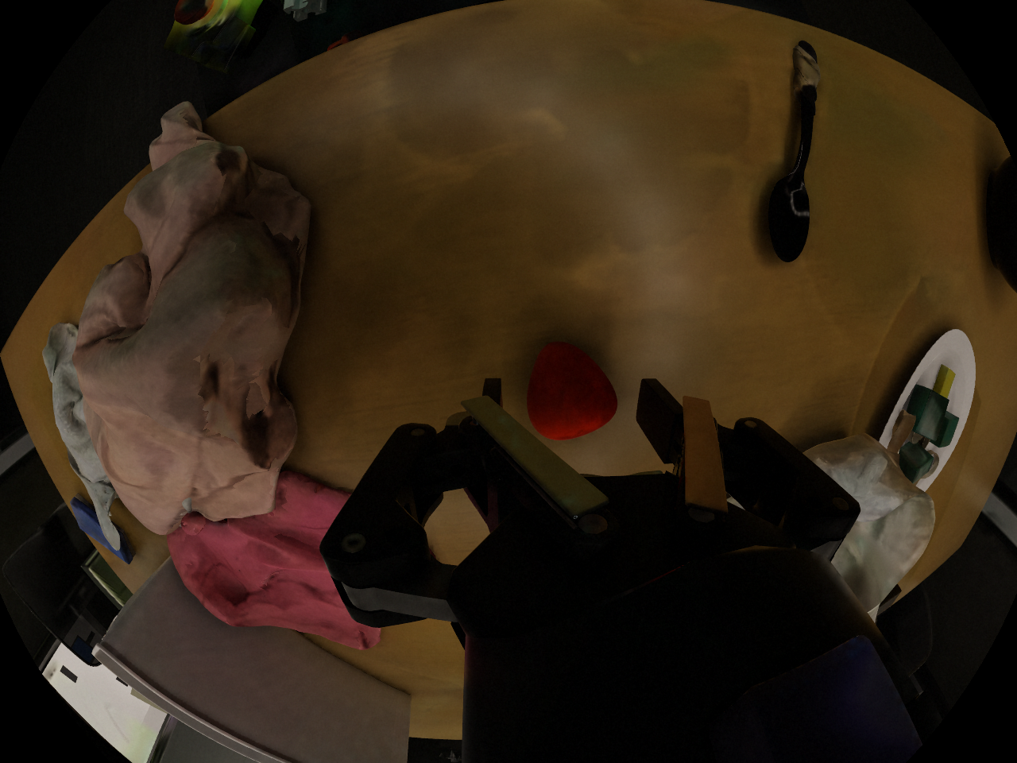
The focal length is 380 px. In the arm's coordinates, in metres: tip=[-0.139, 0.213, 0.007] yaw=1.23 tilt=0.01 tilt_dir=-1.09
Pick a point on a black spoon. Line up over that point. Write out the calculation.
Black spoon: pixel (791, 189)
Going straight down, the gripper lands at: (560, 370)
Offset right in the picture ≈ 0.133 m
Offset up in the picture ≈ 0.113 m
Picture right, in the arm's axes = (cos(yaw), sin(yaw)) = (cos(1.23), sin(1.23)) = (0.334, 0.942)
Picture up, in the arm's axes = (-sin(yaw), cos(yaw)) = (-0.942, 0.334)
Move = offset right · picture right + offset up · picture up = 0.133 · (0.334, 0.942) + 0.113 · (-0.942, 0.334) = (-0.062, 0.163) m
Target = tip + move = (-0.139, 0.213) + (-0.062, 0.163) = (-0.201, 0.376) m
Distance to move = √((-0.062)² + 0.163²) = 0.174 m
Lined up to begin with (within 0.02 m)? 0.174 ≥ 0.02, so no
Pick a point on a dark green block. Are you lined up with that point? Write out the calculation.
Dark green block: pixel (919, 402)
Going straight down, the gripper lands at: (560, 370)
Offset right in the picture ≈ 0.335 m
Offset up in the picture ≈ -0.019 m
Picture right, in the arm's axes = (cos(yaw), sin(yaw)) = (cos(1.23), sin(1.23)) = (0.334, 0.942)
Picture up, in the arm's axes = (-sin(yaw), cos(yaw)) = (-0.942, 0.334)
Move = offset right · picture right + offset up · picture up = 0.335 · (0.334, 0.942) + (-0.019) · (-0.942, 0.334) = (0.130, 0.309) m
Target = tip + move = (-0.139, 0.213) + (0.130, 0.309) = (-0.009, 0.522) m
Distance to move = √(0.130² + 0.309²) = 0.335 m
Lined up (within 0.02 m)? 0.335 ≥ 0.02, so no
